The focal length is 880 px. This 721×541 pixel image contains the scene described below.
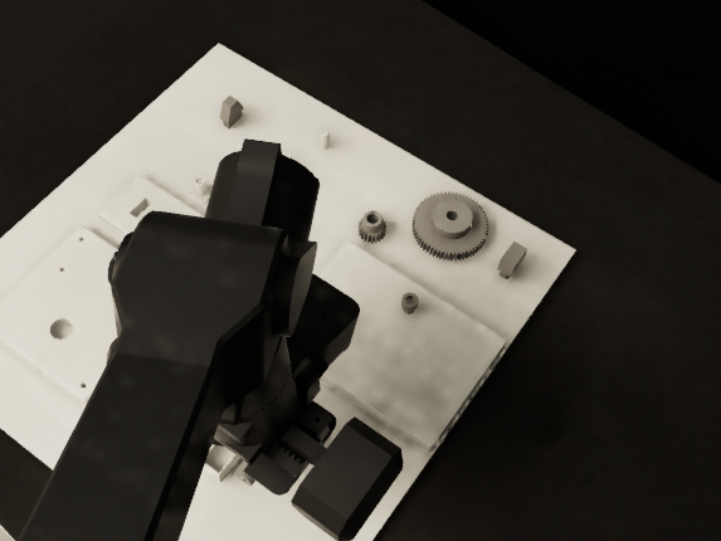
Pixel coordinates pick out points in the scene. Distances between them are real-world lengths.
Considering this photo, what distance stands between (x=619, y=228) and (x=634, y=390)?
14.8 cm

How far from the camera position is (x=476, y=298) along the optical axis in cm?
69.9

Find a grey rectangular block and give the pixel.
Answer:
(511,261)

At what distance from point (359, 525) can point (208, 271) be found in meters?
0.212

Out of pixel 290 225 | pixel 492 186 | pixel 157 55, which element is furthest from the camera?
pixel 157 55

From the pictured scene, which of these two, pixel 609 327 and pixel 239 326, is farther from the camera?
pixel 609 327

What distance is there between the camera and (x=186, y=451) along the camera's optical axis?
0.962ft

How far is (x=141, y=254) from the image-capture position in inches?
13.91

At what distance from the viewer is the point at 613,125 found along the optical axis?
0.802 metres

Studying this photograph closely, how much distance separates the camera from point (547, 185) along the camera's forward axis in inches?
30.13

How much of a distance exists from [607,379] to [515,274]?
0.109m

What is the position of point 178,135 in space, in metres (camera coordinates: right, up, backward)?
(-0.160, 0.118, -0.774)

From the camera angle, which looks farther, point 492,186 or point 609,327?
point 492,186

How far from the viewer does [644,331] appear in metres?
0.696

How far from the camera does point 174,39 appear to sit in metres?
0.840

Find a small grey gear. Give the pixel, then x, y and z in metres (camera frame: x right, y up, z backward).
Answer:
(374, 229), at (0.011, 0.033, -0.710)

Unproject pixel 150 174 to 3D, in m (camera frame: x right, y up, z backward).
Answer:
(-0.179, 0.082, -0.752)

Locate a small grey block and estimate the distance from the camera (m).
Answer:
(228,117), 0.765 m

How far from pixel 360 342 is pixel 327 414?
0.141m

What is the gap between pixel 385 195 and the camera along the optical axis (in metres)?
0.747

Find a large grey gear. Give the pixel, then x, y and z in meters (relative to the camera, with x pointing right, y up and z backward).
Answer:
[444,213], at (0.068, 0.046, -0.715)
